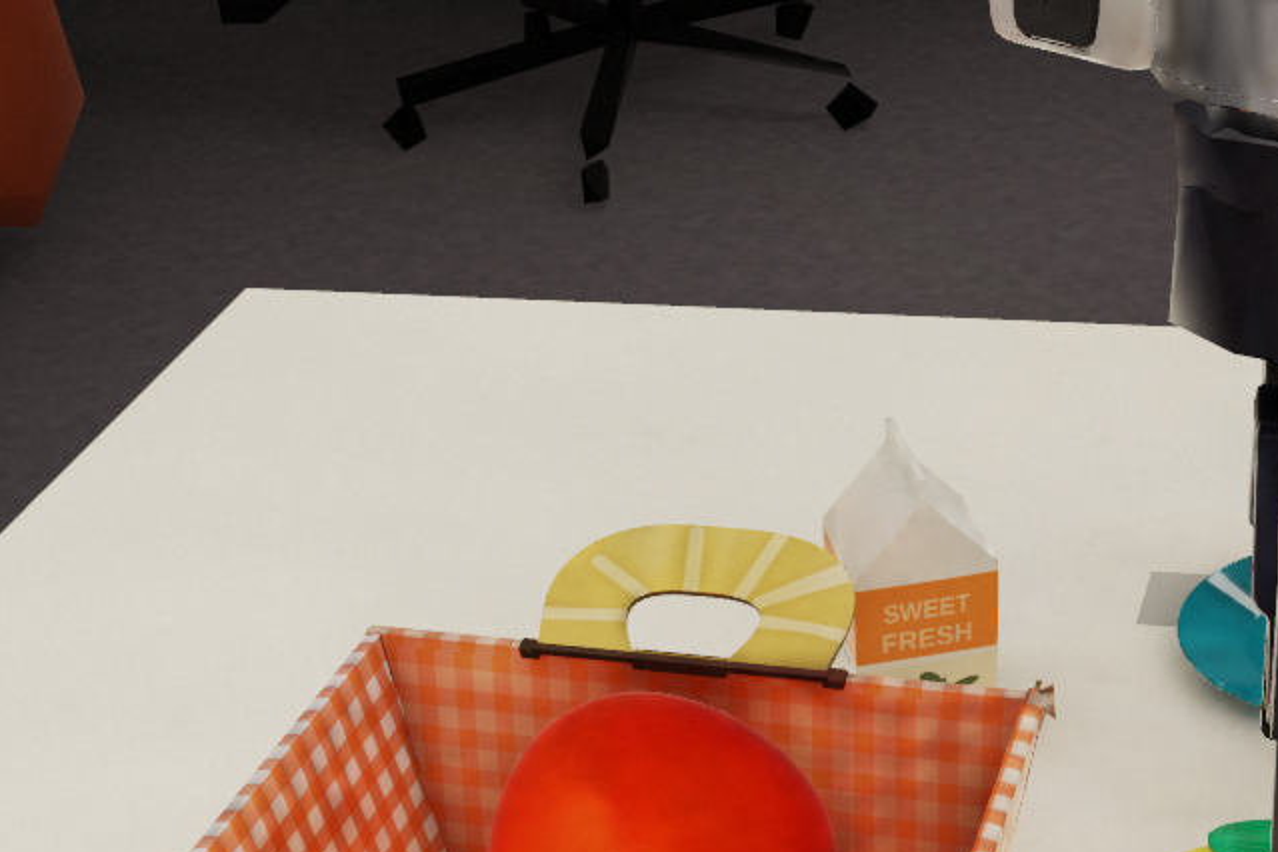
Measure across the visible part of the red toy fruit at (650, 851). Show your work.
Real size ≈ 8.0 cm
Edge pixels: (488, 851), (835, 851)
Size in pixels = 835 - 488 = 347 px
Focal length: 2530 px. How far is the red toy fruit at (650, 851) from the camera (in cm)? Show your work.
Distance = focal length × real size / size in pixels = 2530 × 8.0 / 347 = 58.3 cm
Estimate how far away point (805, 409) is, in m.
0.931
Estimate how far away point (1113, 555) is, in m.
0.822
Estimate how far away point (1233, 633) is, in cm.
76.9
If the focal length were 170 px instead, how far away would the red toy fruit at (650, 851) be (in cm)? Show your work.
Distance = focal length × real size / size in pixels = 170 × 8.0 / 347 = 3.9 cm
